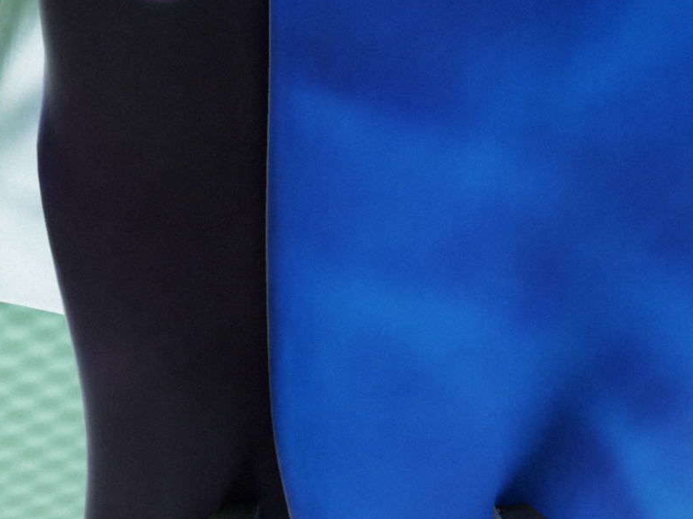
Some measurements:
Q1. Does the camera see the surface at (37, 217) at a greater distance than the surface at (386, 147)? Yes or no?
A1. yes

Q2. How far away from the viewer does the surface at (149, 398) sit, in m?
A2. 0.13

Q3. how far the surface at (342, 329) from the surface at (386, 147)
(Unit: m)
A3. 0.02

